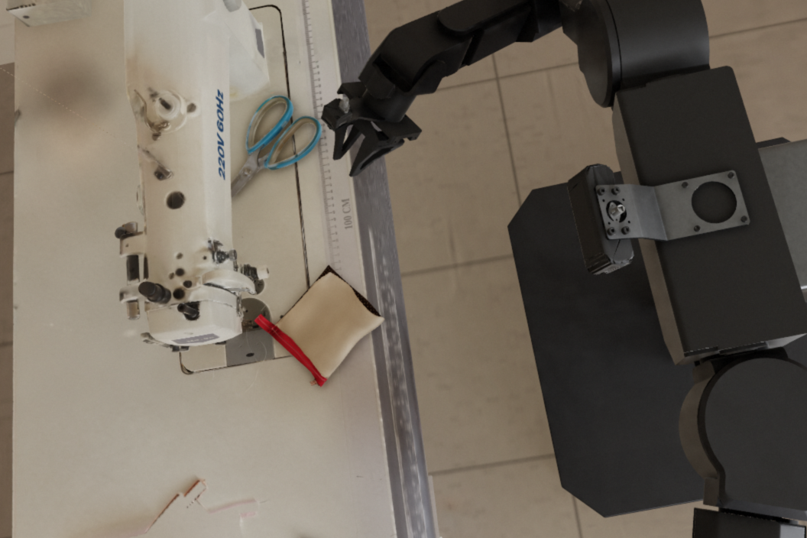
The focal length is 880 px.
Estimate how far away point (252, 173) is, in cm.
122.5
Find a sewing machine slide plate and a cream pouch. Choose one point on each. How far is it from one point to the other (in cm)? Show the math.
Sewing machine slide plate: pixel (241, 351), depth: about 116.2 cm
Cream pouch: pixel (322, 319), depth: about 115.2 cm
Difference in the image plane: about 11.6 cm
Depth difference = 116.2 - 115.2 = 1.0 cm
Straight-line distance = sqrt(difference in the image plane^2 + depth difference^2) = sqrt(11.6^2 + 1.0^2) = 11.6 cm
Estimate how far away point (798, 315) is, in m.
0.769
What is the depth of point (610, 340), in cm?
160.2
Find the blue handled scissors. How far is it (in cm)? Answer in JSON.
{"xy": [254, 161], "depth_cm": 123.0}
